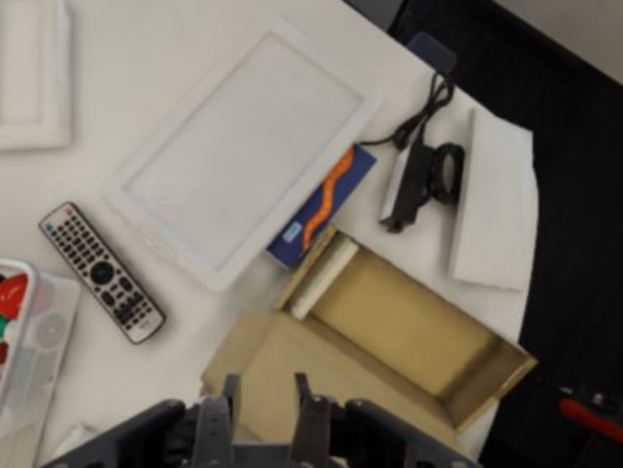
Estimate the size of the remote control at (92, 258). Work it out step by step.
Physical size: about 20.5 cm
Endpoints: (54, 210), (153, 334)
Size in the image = sqrt((153 - 54)^2 + (334 - 210)^2) = 159 px
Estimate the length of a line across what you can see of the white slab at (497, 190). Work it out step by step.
Physical size: about 23.3 cm
Endpoints: (485, 285), (507, 122)
Size in the image = sqrt((507 - 485)^2 + (285 - 122)^2) = 164 px
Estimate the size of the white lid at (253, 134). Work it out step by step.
Physical size: about 33.3 cm
Endpoints: (155, 250), (325, 51)
Size in the image = sqrt((325 - 155)^2 + (250 - 51)^2) = 262 px
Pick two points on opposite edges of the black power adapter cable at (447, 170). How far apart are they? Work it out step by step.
Physical size: about 7.8 cm
Endpoints: (439, 202), (455, 145)
Size in the image = sqrt((455 - 439)^2 + (202 - 145)^2) = 59 px
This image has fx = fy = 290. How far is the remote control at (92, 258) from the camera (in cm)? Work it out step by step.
Depth = focal length * physical size / size in the image = 290 * 20.5 / 159 = 37.4 cm
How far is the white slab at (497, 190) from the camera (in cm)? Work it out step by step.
Depth = focal length * physical size / size in the image = 290 * 23.3 / 164 = 41.2 cm
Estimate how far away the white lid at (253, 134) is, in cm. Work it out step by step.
Depth = focal length * physical size / size in the image = 290 * 33.3 / 262 = 36.9 cm
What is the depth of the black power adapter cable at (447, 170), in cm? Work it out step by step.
Depth = focal length * physical size / size in the image = 290 * 7.8 / 59 = 38.3 cm
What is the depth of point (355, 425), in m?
0.125
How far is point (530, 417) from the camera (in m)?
1.101
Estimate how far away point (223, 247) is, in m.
0.349
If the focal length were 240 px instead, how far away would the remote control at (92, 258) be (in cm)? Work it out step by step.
Depth = focal length * physical size / size in the image = 240 * 20.5 / 159 = 30.9 cm
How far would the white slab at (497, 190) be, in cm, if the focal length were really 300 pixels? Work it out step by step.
Depth = focal length * physical size / size in the image = 300 * 23.3 / 164 = 42.6 cm
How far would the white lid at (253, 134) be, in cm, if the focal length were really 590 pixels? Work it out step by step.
Depth = focal length * physical size / size in the image = 590 * 33.3 / 262 = 75.0 cm
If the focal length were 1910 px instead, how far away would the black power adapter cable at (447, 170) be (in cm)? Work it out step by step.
Depth = focal length * physical size / size in the image = 1910 * 7.8 / 59 = 252.5 cm
